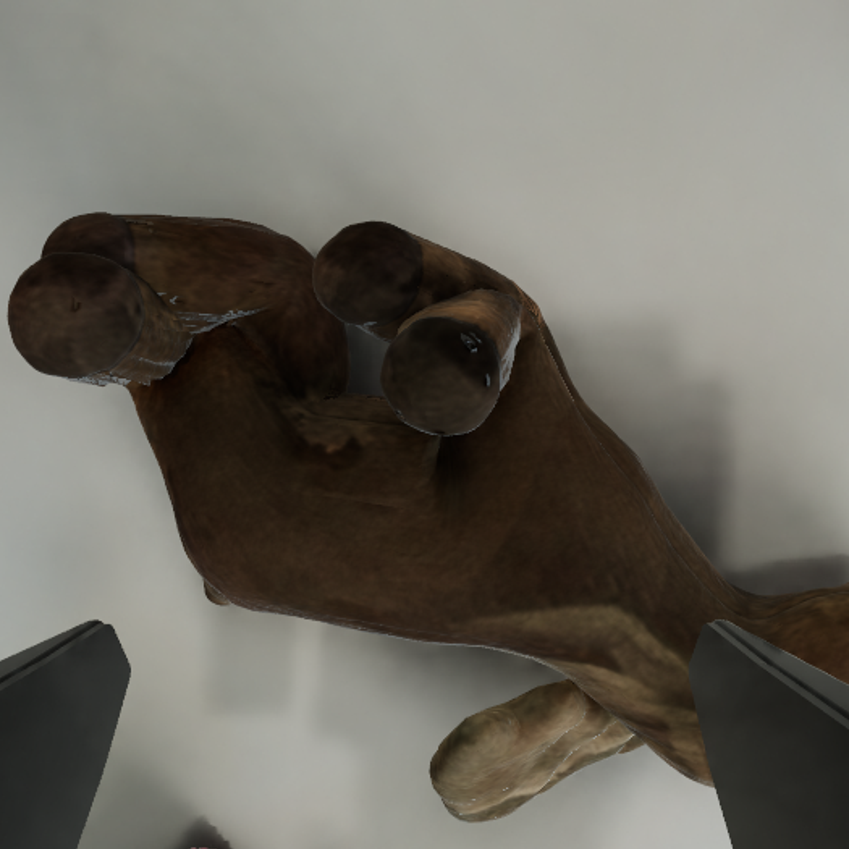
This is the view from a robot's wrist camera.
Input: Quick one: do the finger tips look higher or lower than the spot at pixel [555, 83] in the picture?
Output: The finger tips are lower in the picture.
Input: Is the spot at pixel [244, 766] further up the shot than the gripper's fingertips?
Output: No.
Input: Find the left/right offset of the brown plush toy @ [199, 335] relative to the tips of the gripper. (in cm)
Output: It's 5.1 cm left.
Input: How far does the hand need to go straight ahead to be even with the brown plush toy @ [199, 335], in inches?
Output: Looks like 3.9 in.
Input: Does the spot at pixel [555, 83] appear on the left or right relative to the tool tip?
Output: I'd say right.
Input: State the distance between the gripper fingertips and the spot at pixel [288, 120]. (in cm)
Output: Looks like 16.8 cm.
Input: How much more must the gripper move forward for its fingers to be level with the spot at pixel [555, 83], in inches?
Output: 6.7 in in the pointing direction.
